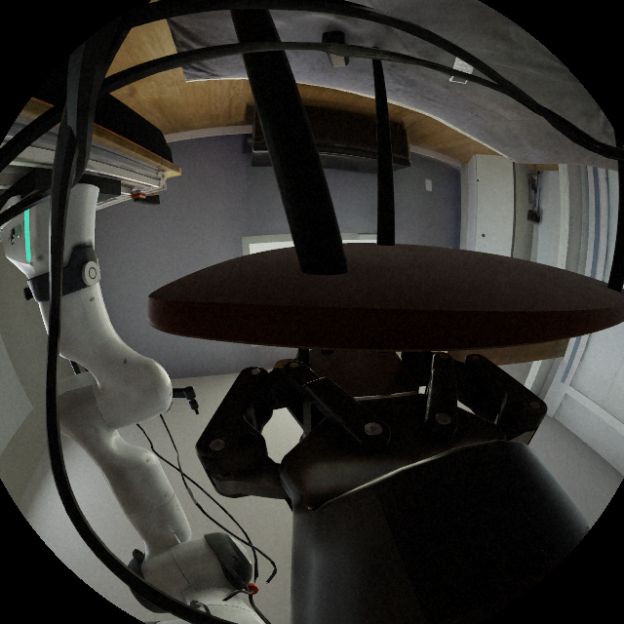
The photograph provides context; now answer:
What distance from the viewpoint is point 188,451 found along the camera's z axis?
1428 millimetres

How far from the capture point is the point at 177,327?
0.349 ft

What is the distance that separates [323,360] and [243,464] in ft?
0.377

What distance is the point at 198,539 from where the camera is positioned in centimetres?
23.4

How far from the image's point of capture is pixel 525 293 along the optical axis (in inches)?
4.59

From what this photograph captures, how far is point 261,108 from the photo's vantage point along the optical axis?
0.356ft

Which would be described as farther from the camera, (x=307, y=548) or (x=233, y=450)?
(x=233, y=450)

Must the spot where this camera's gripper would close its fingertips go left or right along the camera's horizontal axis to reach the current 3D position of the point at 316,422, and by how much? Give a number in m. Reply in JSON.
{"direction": "left", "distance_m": 0.029}

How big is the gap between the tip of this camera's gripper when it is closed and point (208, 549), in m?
0.380

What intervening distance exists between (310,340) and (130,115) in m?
0.470

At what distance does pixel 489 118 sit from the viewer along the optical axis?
19.85 inches

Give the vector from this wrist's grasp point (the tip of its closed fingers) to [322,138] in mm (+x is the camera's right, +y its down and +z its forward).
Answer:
(42, -1257, 1264)

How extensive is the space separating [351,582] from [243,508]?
5.187 feet

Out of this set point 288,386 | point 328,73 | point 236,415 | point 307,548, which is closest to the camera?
point 307,548

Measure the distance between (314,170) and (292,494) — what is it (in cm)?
15.3

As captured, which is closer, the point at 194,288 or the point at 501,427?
the point at 501,427

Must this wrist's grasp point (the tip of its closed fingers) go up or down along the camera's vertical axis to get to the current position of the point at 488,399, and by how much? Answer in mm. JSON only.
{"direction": "down", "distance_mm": 21}

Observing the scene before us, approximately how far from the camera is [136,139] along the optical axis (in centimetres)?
26.9

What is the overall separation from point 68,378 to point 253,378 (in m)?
0.410

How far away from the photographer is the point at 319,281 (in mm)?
137

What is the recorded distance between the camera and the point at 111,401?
0.261m

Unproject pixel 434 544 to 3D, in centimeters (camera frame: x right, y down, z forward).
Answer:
(1.8, 3.4, 2.1)

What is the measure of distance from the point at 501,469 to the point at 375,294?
0.090 metres

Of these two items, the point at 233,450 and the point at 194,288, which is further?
the point at 194,288

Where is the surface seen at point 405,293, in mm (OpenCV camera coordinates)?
(45, -9, 112)

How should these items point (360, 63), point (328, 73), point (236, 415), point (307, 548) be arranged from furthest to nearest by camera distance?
point (328, 73)
point (360, 63)
point (236, 415)
point (307, 548)

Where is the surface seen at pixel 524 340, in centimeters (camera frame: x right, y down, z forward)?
(10.4, 1.4, 8.7)
